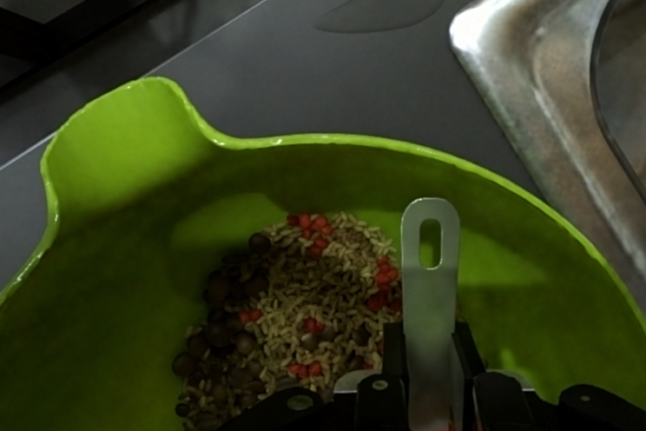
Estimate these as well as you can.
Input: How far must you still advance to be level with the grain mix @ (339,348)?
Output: 37mm.
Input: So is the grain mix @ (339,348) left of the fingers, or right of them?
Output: Left, no doubt.
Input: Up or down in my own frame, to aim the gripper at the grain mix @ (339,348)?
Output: Move the gripper down.
